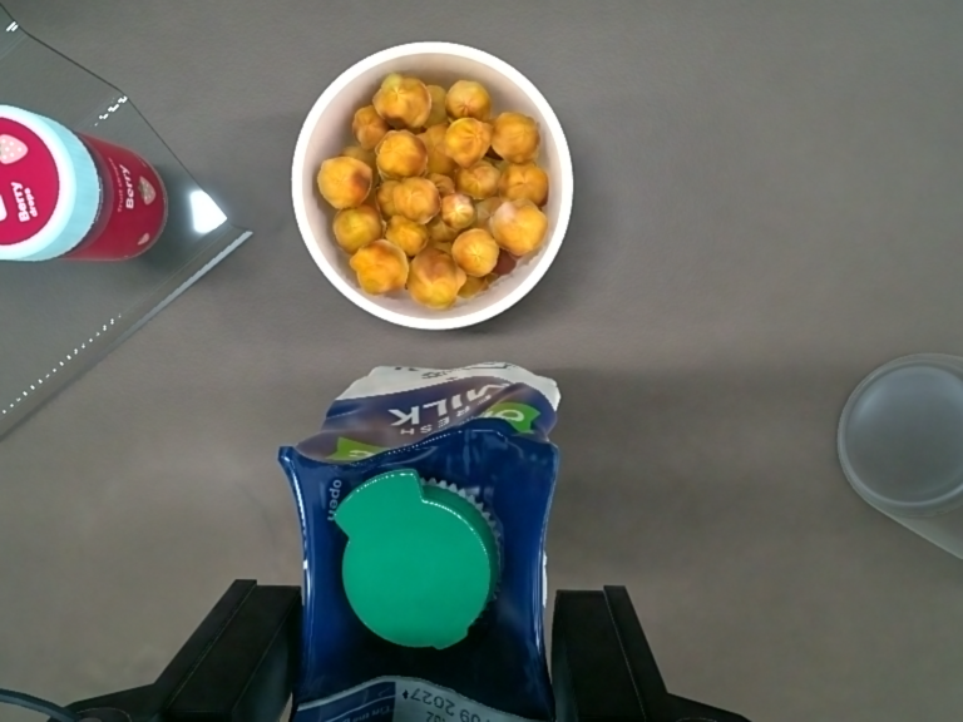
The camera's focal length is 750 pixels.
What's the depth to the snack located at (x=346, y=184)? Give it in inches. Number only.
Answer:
12.3
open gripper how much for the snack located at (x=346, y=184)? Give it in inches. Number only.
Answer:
0.9
